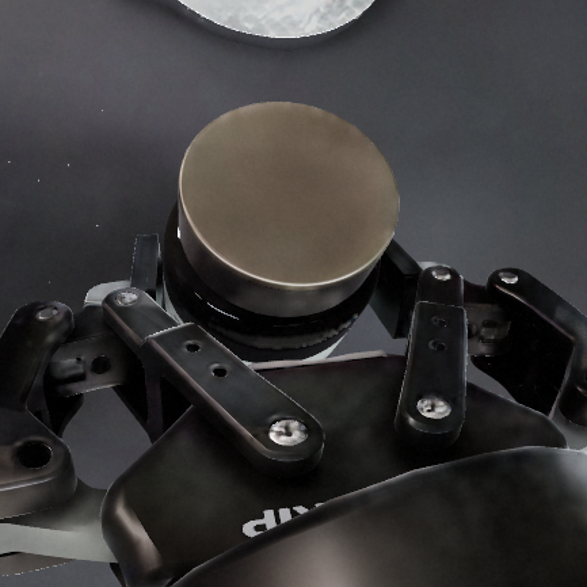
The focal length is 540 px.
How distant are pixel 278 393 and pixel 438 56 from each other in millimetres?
258

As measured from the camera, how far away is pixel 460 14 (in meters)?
0.284

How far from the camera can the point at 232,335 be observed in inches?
5.43

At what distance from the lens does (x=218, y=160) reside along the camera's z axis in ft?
0.412

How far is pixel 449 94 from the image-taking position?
0.288 meters

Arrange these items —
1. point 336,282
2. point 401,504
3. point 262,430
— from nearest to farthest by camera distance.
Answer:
point 401,504 → point 262,430 → point 336,282

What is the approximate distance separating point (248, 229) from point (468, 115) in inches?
8.79

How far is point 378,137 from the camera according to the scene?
0.280 metres

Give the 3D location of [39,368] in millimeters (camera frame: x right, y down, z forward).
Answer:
(-49, 17, 99)

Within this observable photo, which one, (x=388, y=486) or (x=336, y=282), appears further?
(x=336, y=282)

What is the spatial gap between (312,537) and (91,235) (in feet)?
0.764

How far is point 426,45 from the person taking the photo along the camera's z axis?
0.281m

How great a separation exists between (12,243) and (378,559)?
0.827 ft

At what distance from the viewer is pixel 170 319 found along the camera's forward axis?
4.57 inches

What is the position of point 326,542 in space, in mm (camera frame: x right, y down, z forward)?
(4, 24, 50)

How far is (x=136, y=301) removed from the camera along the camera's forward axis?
12.1 centimetres

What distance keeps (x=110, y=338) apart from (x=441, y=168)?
0.227m

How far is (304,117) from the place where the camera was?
5.36 inches

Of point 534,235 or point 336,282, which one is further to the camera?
point 534,235

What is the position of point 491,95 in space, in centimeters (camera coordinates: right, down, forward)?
(12.3, -10.9, 29.4)

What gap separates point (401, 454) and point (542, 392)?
0.195 feet

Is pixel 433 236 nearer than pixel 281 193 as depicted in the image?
No

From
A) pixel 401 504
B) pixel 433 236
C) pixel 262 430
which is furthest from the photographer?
pixel 433 236
